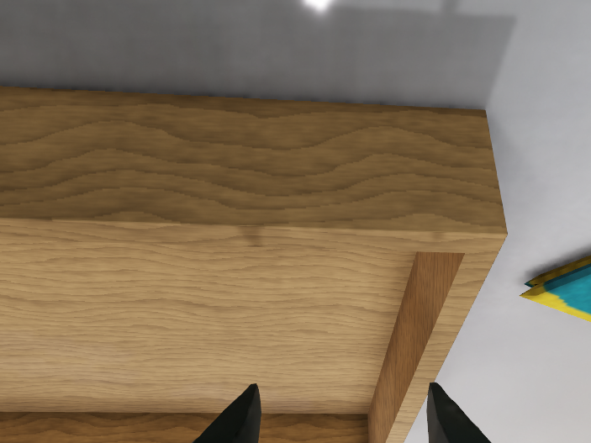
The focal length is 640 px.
Input: Give the along-axis distance from the fingertip plane to the spot at pixel (247, 67). [cm] Roughly is fine.
Output: 5 cm
Input: right of the claw: the spot at pixel (135, 378)?
Output: no
Input: how much further forward from the jaw tips to the spot at pixel (135, 378)
[cm] Roughly is fine.
Output: 11 cm
